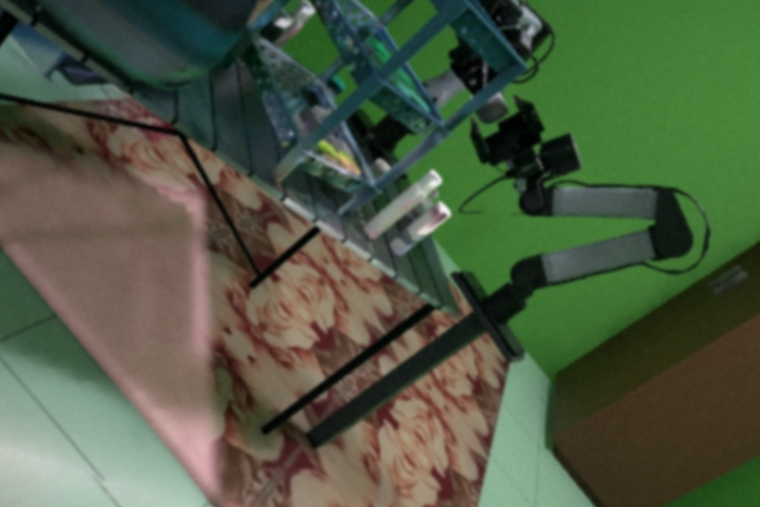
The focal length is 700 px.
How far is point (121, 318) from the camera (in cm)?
134.9
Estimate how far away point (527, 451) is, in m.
2.608
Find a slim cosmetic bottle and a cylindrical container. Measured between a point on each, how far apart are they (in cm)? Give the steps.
Slim cosmetic bottle: pixel (368, 227), depth ≈ 117.3 cm
Cylindrical container: pixel (441, 212), depth ≈ 118.5 cm
Offset across the image ≈ 12.5 cm
Depth offset = 118.5 - 117.3 = 1.2 cm
Distance = √(offset across the image² + depth offset²) = √(12.5² + 1.2²) = 12.6 cm
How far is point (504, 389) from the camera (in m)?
2.842
